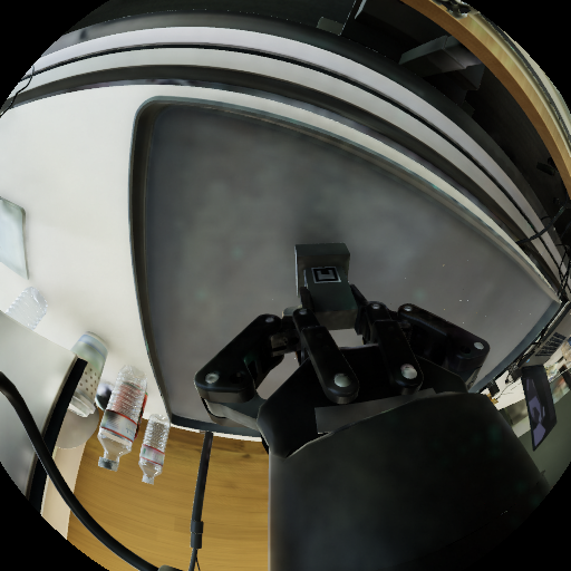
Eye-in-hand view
(1) left/right distance from the fingertips to the water bottle at 132,383
Measure in centimetres. Roughly is fine. Spell it out.
Solution: left twenty-nine centimetres
(2) Determine, in the wrist camera frame, whether the TCP must shift up or down to point straight at the water bottle at 132,383.
Solution: down
(3) how far ahead along the gripper direction is the water bottle at 132,383
Measure in centimetres. Roughly is fine. Spell it out.
Solution: seven centimetres
